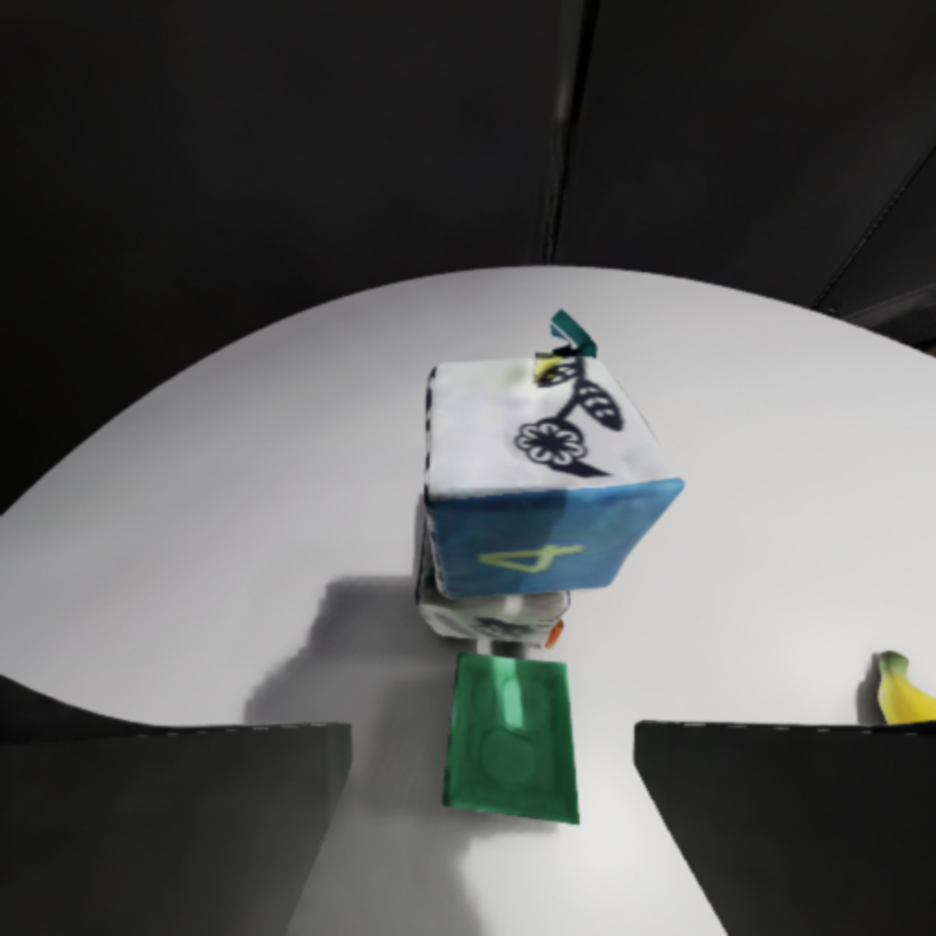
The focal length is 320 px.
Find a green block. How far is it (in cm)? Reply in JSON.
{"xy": [523, 765], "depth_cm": 13.6}
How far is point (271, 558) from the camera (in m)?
0.263
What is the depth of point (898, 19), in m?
0.745
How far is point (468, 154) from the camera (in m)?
0.628
